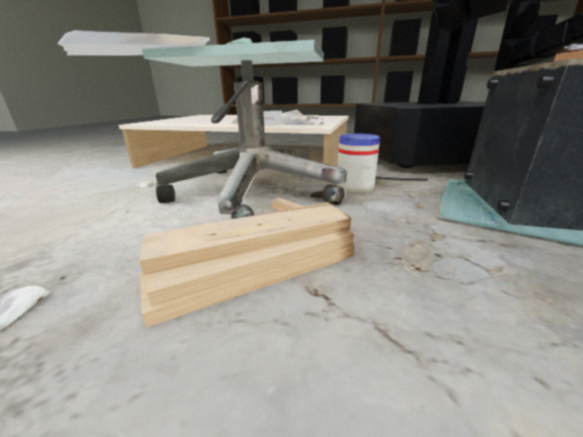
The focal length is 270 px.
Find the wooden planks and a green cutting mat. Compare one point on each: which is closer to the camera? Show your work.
Wooden planks: at (281, 255), depth ~ 45.2 cm
Green cutting mat: at (466, 204), depth ~ 73.7 cm
Depths: 45.2 < 73.7
Closer to the camera: wooden planks
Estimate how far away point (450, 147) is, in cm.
102.0
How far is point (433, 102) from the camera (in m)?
1.200
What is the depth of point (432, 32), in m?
1.134
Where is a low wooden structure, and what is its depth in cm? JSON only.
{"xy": [149, 134], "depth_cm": 127.8}
